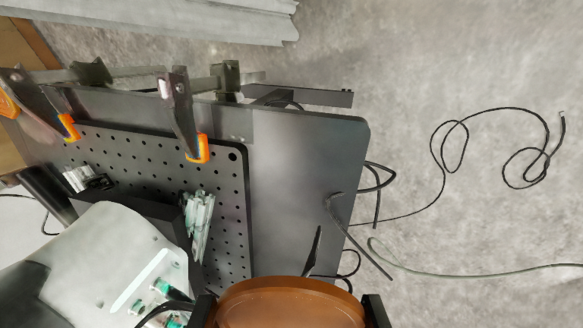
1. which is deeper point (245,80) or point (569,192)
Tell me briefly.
point (569,192)
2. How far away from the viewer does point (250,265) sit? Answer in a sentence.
Point (250,265) sits about 33.1 cm away.
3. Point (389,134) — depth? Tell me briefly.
Close to 101.7 cm.
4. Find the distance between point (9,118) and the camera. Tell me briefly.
34.7 cm or so.
